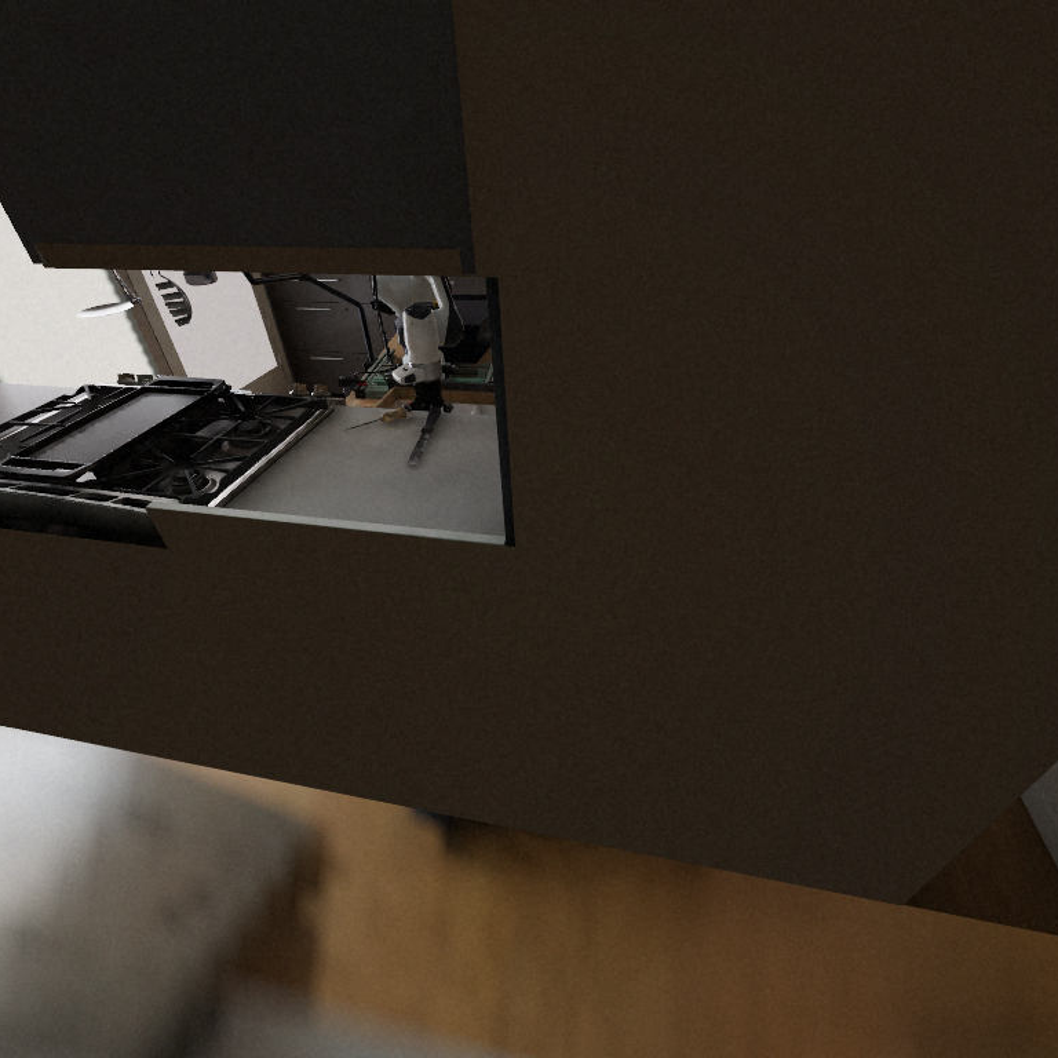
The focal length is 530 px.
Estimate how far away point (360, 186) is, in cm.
57.4
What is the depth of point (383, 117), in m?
0.532
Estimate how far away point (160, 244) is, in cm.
65.5
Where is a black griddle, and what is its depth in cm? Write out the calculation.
Pixel: (83, 444)
Edges: (31, 477), (220, 378)
Size in pixels = √((220 - 31)² + (477 - 378)²) = 213 px
Real size ≈ 51.2 cm
Distance from the camera = focal length · real size / size in pixels = 530 · 51.2 / 213 = 127.4 cm
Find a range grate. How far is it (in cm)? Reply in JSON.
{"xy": [291, 402], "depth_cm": 148.7}
